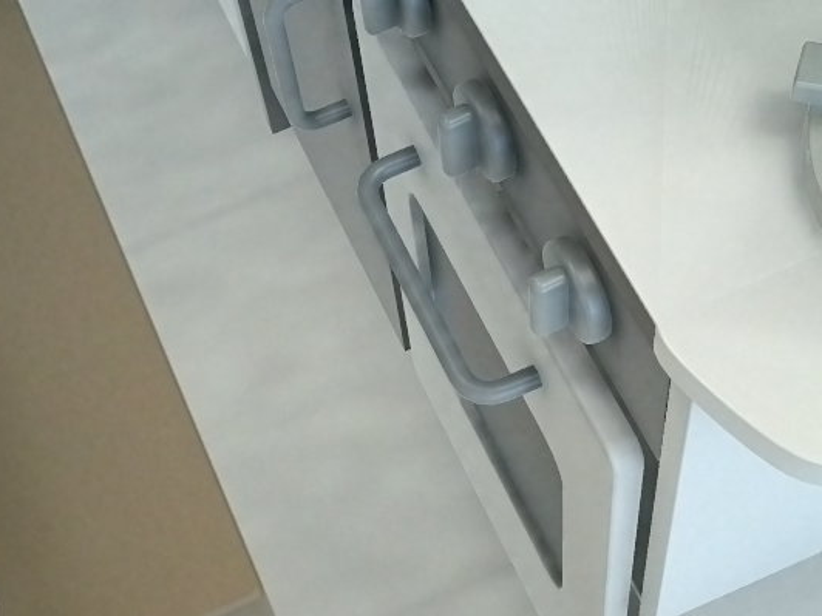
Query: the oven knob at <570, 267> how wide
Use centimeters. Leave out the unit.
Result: 2.4
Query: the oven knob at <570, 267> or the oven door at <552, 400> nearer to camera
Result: oven knob
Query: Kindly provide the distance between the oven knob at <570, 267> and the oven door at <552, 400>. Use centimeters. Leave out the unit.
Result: 9.8
